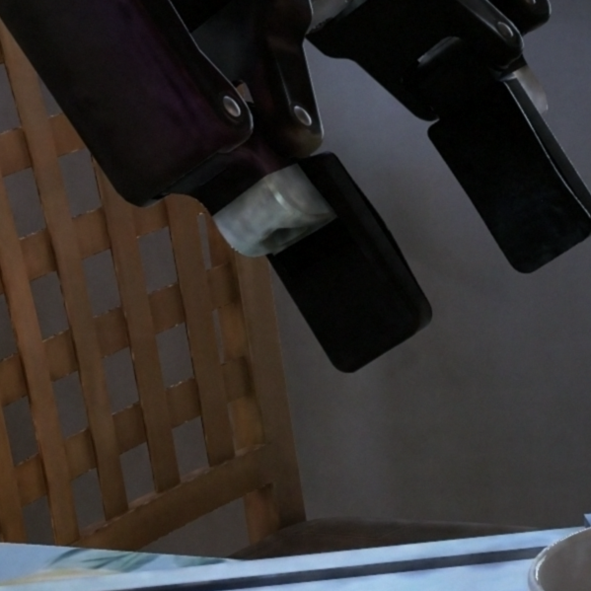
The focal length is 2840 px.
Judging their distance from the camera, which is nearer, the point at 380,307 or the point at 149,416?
the point at 380,307

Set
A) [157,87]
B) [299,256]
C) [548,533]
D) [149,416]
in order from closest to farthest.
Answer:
1. [157,87]
2. [299,256]
3. [548,533]
4. [149,416]

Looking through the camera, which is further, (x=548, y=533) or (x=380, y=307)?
(x=548, y=533)

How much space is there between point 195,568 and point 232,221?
0.369 metres

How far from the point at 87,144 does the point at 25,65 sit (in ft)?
4.198

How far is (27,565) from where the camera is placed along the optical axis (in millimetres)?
1007

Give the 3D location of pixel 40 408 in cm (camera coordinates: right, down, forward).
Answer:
(-15.8, 7.0, 176.1)

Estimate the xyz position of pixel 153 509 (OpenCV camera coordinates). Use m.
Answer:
(-0.093, 0.140, 1.851)

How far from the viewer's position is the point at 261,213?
51.8 cm

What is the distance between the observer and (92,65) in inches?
20.05

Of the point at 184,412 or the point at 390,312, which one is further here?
the point at 184,412

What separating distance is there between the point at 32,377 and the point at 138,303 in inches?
4.69

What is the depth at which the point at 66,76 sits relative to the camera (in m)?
0.513

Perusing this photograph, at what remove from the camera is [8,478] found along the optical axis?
1.728 metres

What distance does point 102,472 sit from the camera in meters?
1.815

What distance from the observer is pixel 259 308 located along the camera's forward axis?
6.317 feet

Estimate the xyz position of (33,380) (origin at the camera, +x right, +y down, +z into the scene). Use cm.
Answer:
(-16.2, 5.3, 175.6)

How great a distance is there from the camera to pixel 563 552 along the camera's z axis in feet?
2.333

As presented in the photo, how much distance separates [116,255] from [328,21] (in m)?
1.259

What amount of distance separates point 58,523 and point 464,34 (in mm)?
1220

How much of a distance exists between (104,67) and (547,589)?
0.807 ft

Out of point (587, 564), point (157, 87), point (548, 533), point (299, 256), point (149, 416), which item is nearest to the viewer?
point (157, 87)

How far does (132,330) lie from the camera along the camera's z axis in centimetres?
184.2
